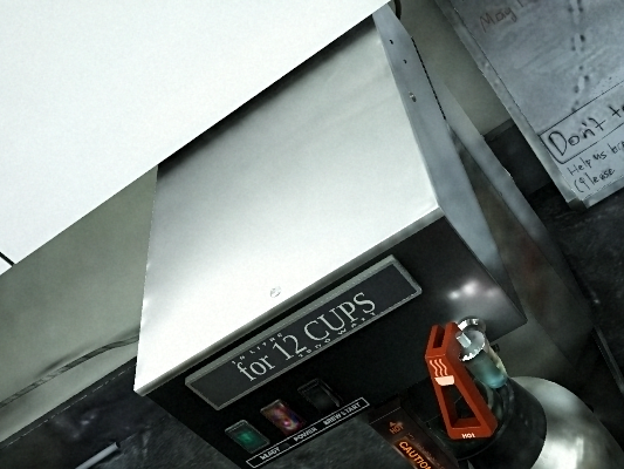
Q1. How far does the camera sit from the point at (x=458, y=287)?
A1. I'd say 50.4 cm.

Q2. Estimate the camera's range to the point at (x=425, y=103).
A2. That's 67.0 cm.

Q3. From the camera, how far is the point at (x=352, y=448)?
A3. I'd estimate 103.0 cm.

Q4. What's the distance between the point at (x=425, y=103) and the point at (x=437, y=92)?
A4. Straight line: 11.8 cm.

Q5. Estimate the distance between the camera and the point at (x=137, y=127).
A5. The depth is 69.5 cm.

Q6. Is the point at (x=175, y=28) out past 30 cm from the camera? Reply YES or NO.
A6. YES

